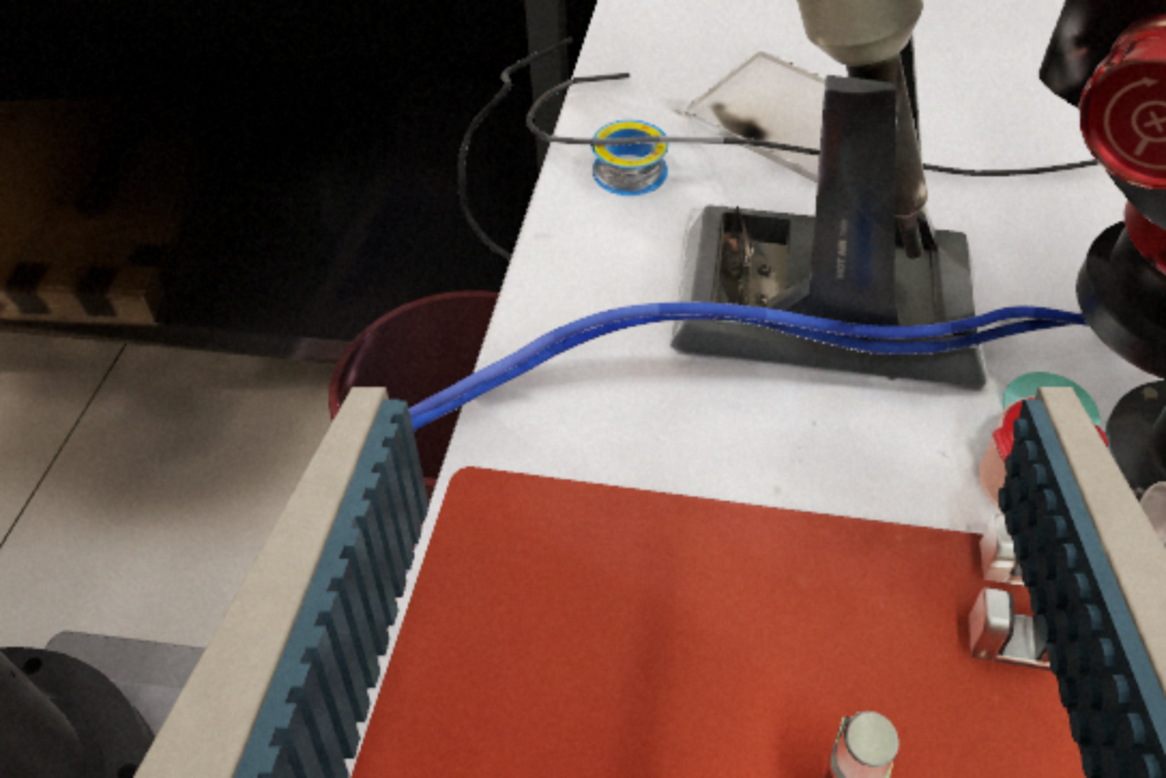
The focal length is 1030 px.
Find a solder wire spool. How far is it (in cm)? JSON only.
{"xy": [645, 179], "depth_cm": 53.7}
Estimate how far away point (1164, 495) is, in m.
0.390
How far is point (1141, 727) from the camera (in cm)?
9.4
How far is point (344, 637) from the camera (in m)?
0.106
